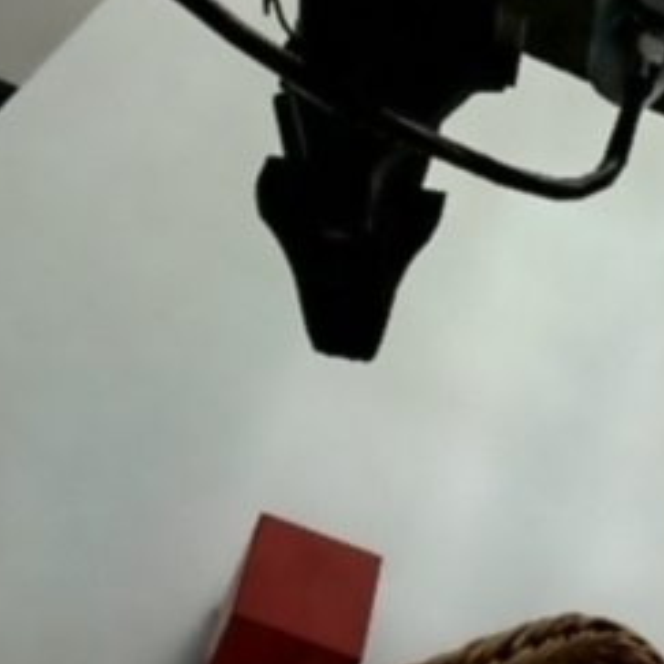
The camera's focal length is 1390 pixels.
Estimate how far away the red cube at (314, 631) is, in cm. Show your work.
Real span: about 5.5 cm
Opposite edges: (224, 598), (363, 649)
Span in pixels = sqrt((363 - 224)^2 + (649 - 598)^2) = 148 px
Distance from the camera = focal length * real span / span in pixels = 1390 * 5.5 / 148 = 51.7 cm
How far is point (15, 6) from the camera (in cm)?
129.6
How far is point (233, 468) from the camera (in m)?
0.604
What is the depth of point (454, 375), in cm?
69.6
